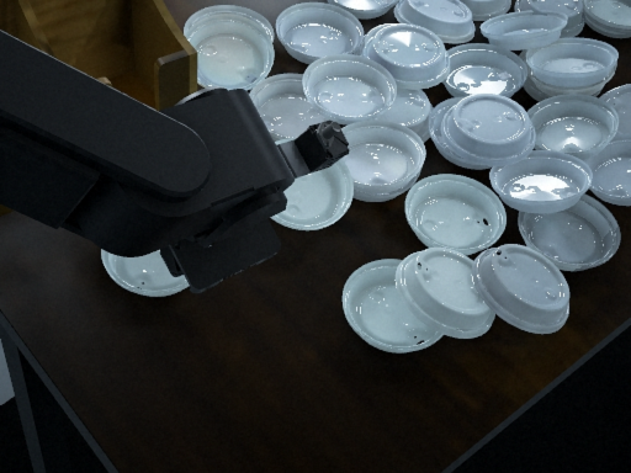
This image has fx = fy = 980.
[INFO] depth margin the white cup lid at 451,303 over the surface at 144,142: 0.302 m
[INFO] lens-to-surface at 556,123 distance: 0.972 m
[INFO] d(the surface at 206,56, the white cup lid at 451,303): 0.366 m
